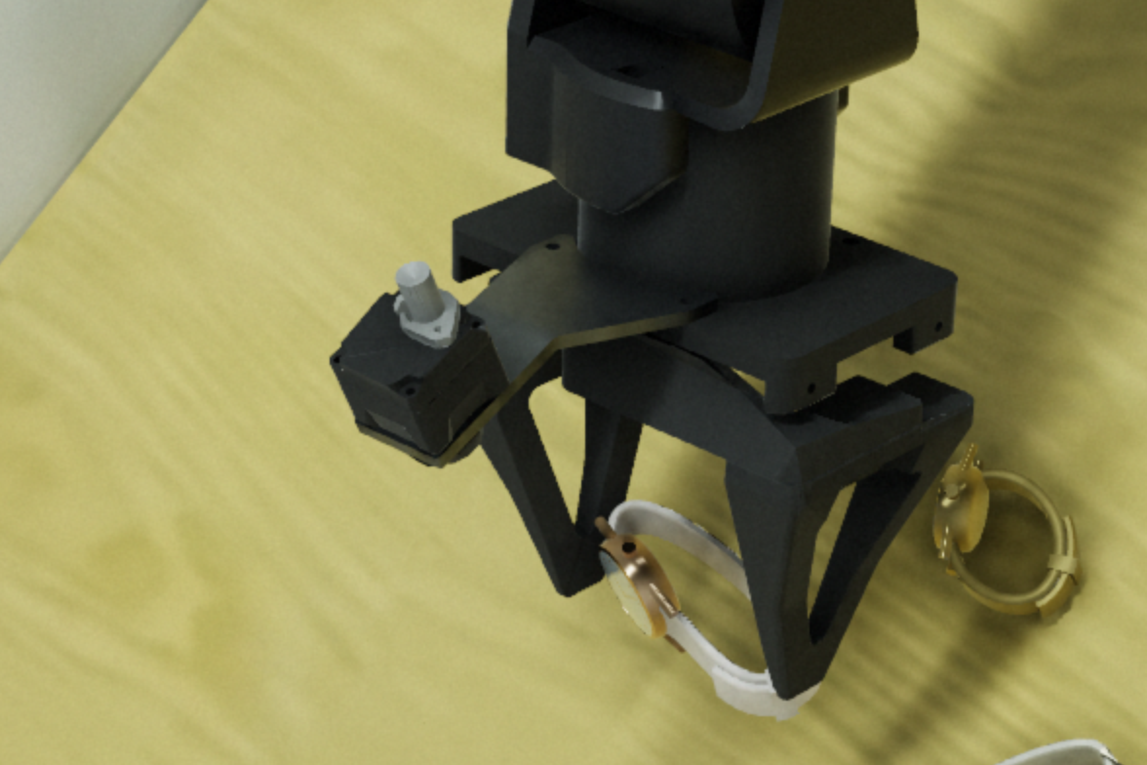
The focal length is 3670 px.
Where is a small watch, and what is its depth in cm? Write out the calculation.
Position in the image: (962, 492)
Edge pixels: (940, 489), (1070, 592)
Size in pixels = √((1070 − 940)² + (592 − 489)²) = 166 px
True size ≈ 4.1 cm
Depth = focal length × true size ÷ size in pixels = 3670 × 4.1 ÷ 166 = 90.6 cm
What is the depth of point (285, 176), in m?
1.051
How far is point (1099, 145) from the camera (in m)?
0.945
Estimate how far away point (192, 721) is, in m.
0.999
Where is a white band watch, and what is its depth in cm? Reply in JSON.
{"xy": [644, 596], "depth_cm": 87.5}
